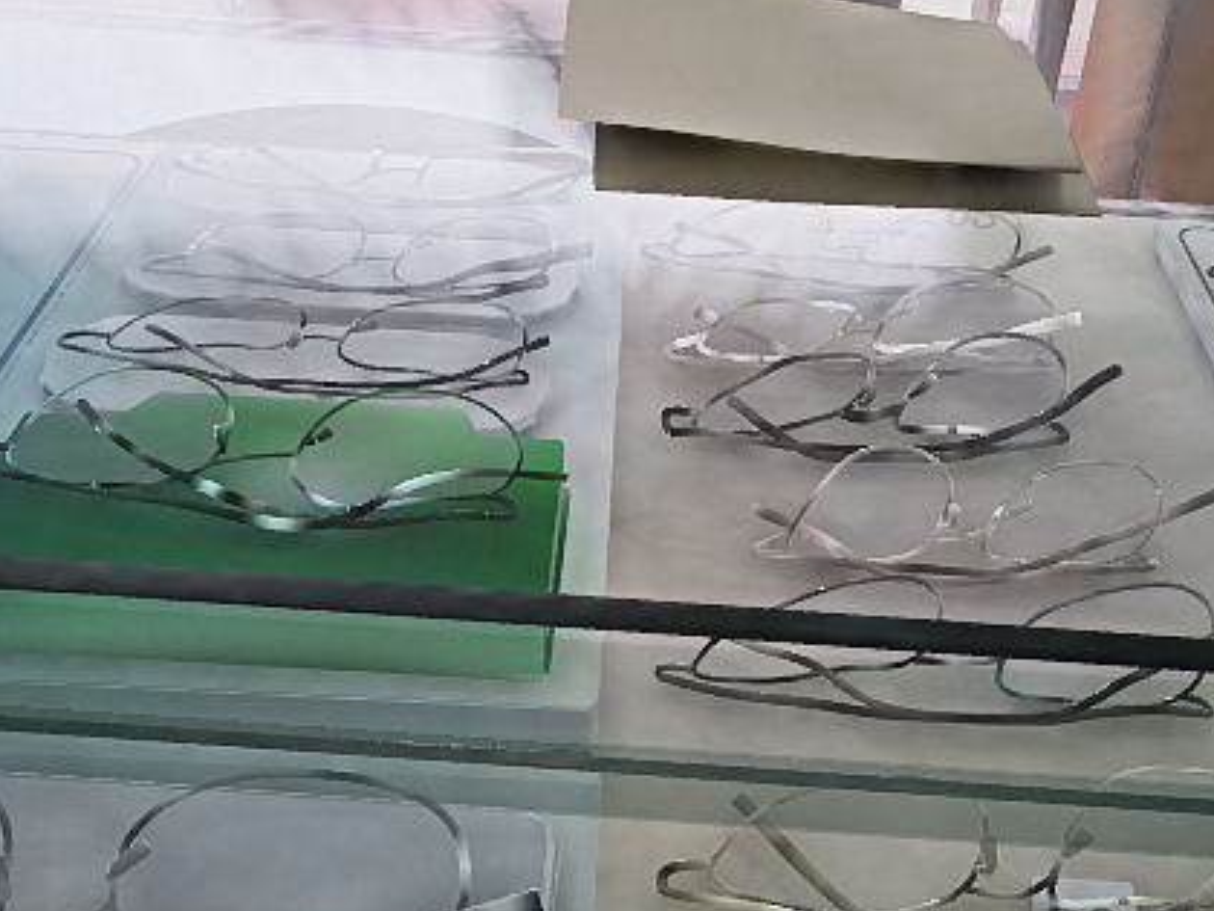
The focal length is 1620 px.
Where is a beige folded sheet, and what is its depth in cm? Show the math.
Position in the image: (718, 111)
Opposite edges: (561, 74), (1054, 108)
Size in pixels = √((1054 − 561)² + (108 − 74)²) = 494 px
Physical size ≈ 5.2 cm
Depth = focal length × physical size ÷ size in pixels = 1620 × 5.2 ÷ 494 = 17.1 cm
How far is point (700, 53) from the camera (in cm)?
18.0
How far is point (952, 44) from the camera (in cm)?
18.4
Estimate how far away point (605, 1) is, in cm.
19.0
